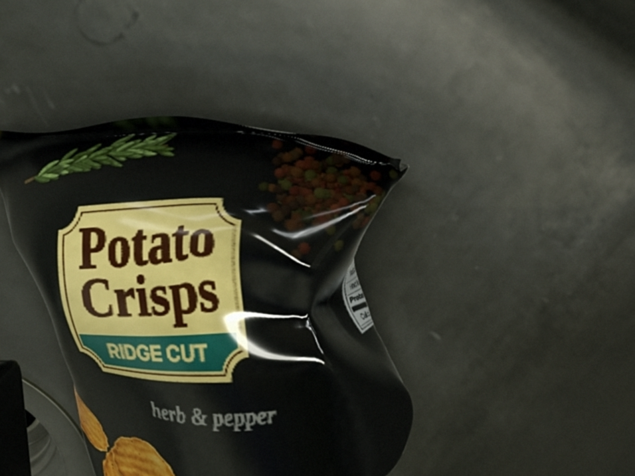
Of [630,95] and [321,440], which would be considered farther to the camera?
[630,95]

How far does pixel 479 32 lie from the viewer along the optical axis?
0.202 metres

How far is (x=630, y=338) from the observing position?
0.703 ft

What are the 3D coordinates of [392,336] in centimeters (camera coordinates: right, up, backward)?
(2.6, -3.5, -24.0)

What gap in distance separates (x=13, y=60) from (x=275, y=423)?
0.130m

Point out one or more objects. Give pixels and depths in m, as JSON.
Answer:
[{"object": "black packet", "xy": [145, 258], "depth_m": 0.181}]

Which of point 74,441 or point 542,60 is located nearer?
point 542,60

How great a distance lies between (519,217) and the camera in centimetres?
22.4

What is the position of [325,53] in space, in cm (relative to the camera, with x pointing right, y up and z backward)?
(0.2, 5.5, -20.3)

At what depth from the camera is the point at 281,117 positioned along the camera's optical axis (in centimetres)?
21.0

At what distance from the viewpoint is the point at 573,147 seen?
0.216 metres

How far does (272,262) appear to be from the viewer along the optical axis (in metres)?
0.174

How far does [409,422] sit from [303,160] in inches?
3.18

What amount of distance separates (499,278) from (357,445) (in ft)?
0.260

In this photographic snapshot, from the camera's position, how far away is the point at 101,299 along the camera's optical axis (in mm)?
185

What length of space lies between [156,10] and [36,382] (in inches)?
5.51

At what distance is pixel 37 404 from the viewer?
25.3cm

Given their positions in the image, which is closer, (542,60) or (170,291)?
(170,291)
